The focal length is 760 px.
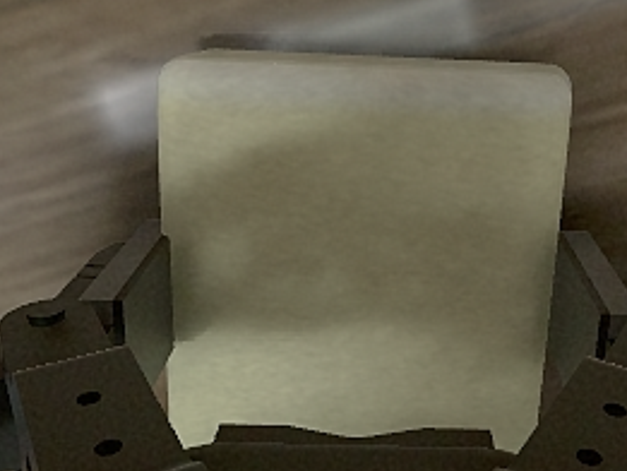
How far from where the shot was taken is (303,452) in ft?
0.28

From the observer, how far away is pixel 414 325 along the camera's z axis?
0.14m

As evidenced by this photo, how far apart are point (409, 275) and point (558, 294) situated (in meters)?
0.03

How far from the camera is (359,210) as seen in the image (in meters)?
0.14

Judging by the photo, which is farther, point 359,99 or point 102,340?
point 359,99

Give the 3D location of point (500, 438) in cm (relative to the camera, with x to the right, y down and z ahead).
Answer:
(3.7, 3.9, 15.1)

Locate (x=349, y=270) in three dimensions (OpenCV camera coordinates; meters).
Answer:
(0.007, 0.006, 0.140)

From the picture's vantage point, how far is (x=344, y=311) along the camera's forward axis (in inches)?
5.63

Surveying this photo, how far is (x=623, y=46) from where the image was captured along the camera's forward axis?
13.7 cm

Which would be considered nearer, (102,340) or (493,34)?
(102,340)

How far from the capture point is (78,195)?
0.517 ft

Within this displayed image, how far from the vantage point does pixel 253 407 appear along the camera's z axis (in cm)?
15.2

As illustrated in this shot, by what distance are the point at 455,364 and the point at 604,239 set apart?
0.04 meters

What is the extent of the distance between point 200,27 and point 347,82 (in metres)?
0.03

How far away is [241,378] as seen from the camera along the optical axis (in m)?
0.15

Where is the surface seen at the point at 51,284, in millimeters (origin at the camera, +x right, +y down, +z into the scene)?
(-53, 9, 165)

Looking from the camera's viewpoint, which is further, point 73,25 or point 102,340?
point 73,25

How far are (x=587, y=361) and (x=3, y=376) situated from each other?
0.244 feet

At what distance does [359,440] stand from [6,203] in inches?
4.00

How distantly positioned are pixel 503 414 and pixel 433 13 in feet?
0.26

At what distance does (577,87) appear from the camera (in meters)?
0.14
